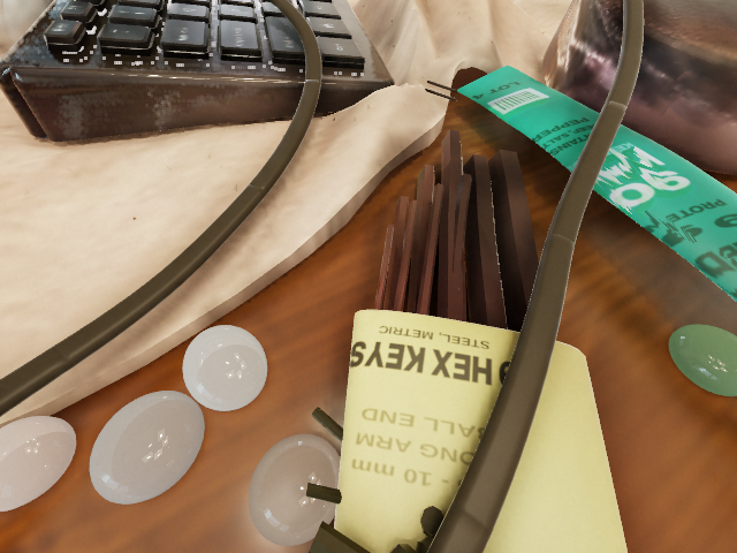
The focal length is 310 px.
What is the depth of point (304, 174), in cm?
10.3
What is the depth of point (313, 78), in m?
0.115
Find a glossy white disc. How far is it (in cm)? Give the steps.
Pixel: (215, 363)
Endpoints: (224, 324), (224, 411)
Apparent size = 411 - 324 = 87 px
True size ≈ 1.9 cm
Depth = focal length * true size / apparent size = 310 * 1.9 / 87 = 6.8 cm
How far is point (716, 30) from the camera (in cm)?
10.8
